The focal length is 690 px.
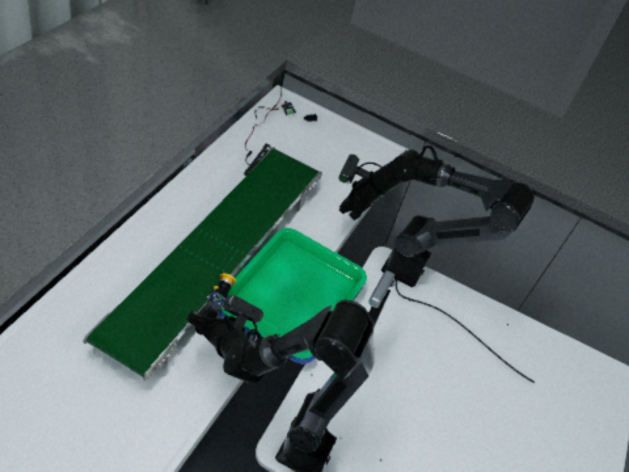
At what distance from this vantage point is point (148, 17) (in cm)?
214.5

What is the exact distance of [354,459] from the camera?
141.3 centimetres

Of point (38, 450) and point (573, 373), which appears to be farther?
point (573, 373)

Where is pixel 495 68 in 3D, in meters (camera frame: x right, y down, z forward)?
(0.608, -0.559, 2.320)

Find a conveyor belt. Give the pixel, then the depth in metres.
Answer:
(171, 350), 1.441 metres

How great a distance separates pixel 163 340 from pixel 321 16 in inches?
53.56

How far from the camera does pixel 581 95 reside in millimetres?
2309

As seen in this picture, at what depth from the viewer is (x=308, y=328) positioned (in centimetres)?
111.2

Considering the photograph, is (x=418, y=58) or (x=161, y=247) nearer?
(x=161, y=247)

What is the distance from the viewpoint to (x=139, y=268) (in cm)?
162.4

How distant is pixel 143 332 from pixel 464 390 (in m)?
0.725

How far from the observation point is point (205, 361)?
4.901 feet

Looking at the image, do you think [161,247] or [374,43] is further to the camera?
[374,43]

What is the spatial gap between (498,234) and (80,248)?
0.927 meters

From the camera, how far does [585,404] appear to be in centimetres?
161.1

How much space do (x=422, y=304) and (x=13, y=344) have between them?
0.936 metres

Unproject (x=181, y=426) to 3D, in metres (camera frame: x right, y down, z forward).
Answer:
(-0.266, 0.381, 1.386)

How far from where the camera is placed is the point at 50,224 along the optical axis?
1538 mm

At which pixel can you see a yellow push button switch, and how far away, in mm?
(218, 300), 1497 mm
